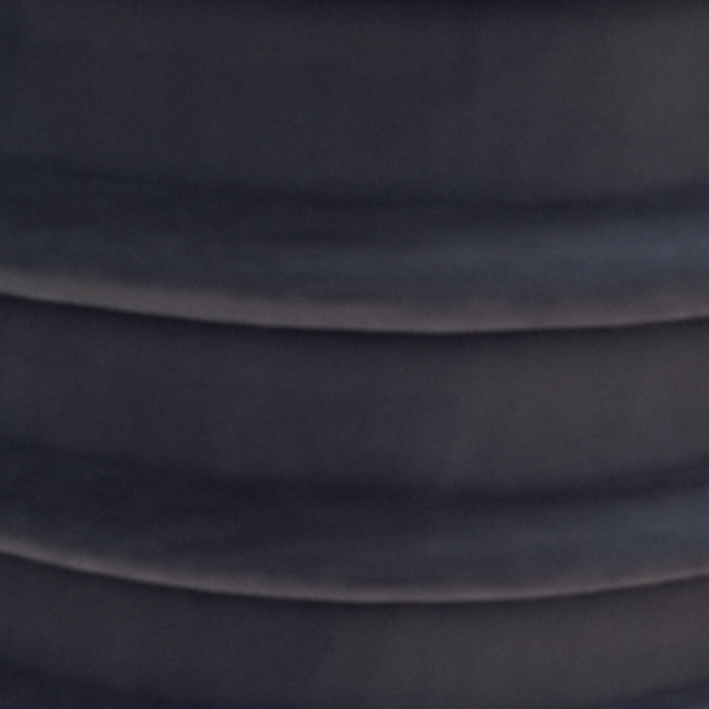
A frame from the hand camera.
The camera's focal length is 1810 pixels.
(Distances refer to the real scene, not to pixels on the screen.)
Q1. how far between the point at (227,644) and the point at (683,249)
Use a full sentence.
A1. Taking depth into account, the point at (227,644) and the point at (683,249) are 0.025 m apart.

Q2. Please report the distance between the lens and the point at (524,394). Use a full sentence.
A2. Along the camera's viewing axis, the point at (524,394) is 0.065 m out.

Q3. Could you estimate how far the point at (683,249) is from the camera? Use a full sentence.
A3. The point at (683,249) is at a depth of 0.060 m.

